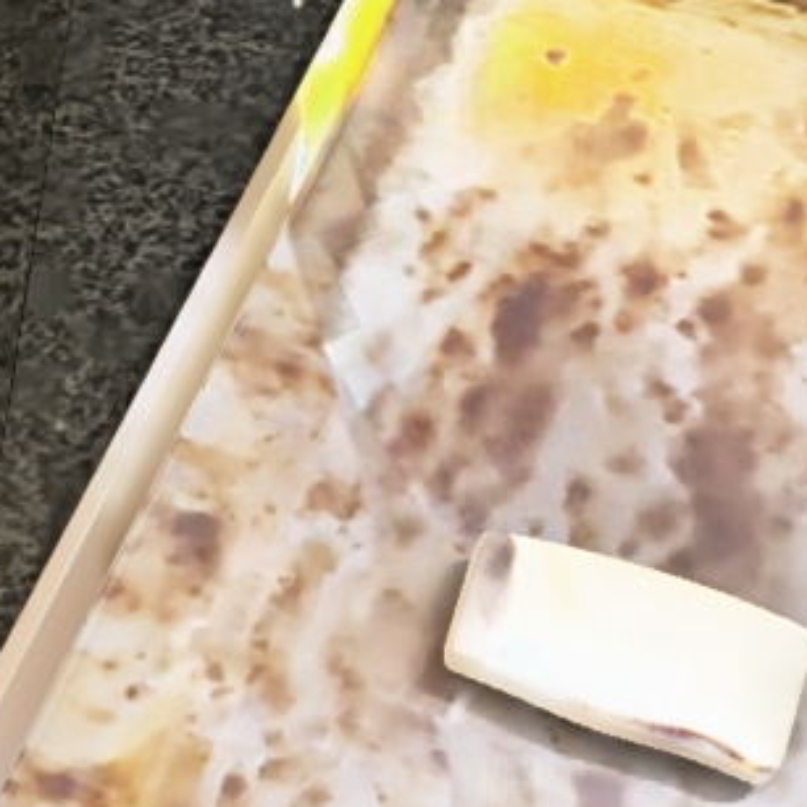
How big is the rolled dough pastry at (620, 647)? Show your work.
True size ≈ 12.6 cm
Endpoints: (460, 593), (795, 707)
Apparent size = √((795 - 460)² + (707 - 593)²) = 354 px
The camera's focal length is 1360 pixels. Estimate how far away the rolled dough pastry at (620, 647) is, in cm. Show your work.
Distance from the camera = focal length · true size / apparent size = 1360 · 12.6 / 354 = 48.4 cm
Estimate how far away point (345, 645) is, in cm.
53.3
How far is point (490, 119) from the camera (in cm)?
67.9
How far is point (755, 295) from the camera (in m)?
0.619
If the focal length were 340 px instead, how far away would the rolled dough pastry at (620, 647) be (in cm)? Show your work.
Distance from the camera = focal length · true size / apparent size = 340 · 12.6 / 354 = 12.1 cm
